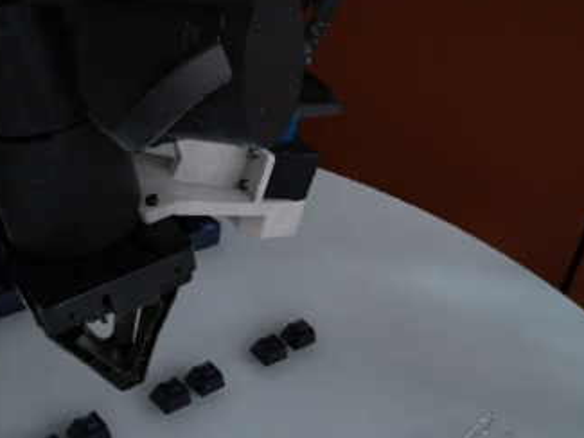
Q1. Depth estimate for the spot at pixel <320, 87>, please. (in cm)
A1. About 87.4 centimetres.

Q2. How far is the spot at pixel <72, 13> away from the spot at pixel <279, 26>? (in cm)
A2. About 6.6 centimetres.

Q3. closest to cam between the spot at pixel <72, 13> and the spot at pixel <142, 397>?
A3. The spot at pixel <72, 13>.

